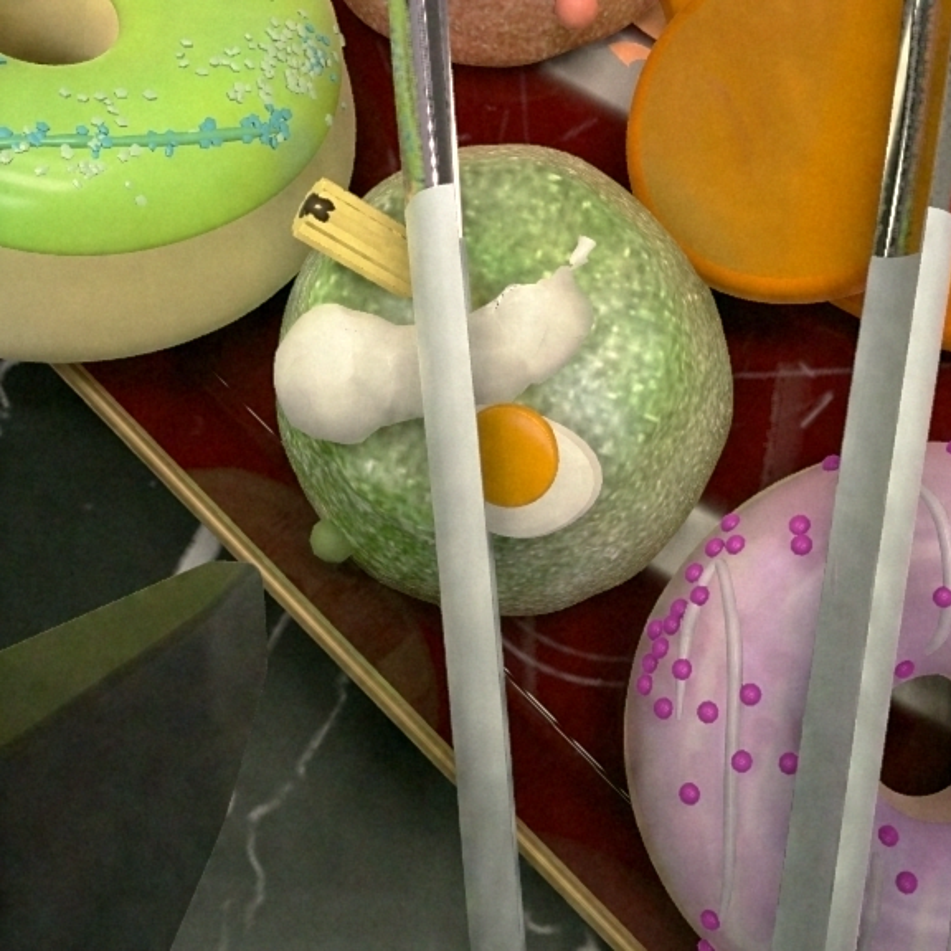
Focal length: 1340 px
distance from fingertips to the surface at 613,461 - 1.3 in.
